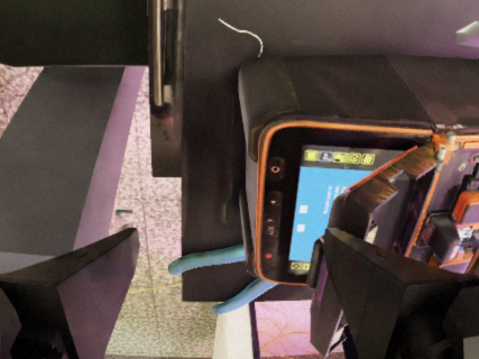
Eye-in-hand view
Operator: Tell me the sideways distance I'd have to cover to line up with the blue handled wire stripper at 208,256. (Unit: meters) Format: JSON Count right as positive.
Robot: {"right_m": -0.020}
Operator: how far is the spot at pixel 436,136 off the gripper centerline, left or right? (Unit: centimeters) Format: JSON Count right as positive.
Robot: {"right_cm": 10.6}
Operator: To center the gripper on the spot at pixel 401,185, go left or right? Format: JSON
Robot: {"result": "right"}
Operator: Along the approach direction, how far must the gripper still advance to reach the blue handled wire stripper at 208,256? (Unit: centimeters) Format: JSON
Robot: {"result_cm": 15.8}
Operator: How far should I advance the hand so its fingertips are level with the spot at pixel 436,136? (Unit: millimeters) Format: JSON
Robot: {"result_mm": 42}
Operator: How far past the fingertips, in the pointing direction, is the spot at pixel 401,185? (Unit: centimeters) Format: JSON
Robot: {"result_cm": 4.6}
